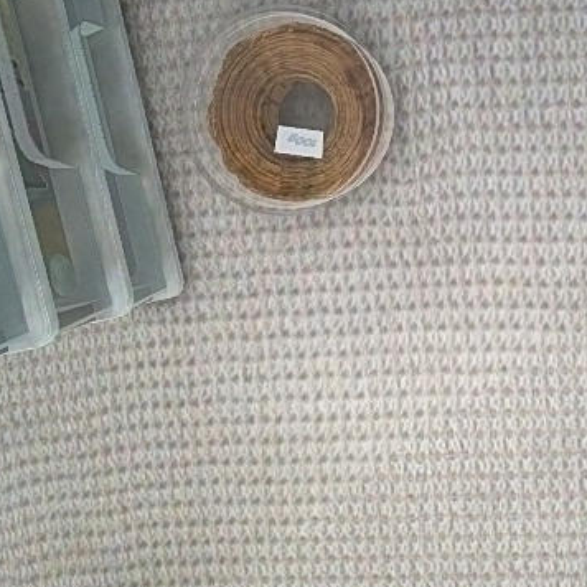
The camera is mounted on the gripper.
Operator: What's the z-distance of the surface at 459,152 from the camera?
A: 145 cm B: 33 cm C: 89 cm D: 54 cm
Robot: B
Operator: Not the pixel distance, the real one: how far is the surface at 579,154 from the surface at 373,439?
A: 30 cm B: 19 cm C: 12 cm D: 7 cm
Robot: B
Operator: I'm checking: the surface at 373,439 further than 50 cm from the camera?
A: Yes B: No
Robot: B
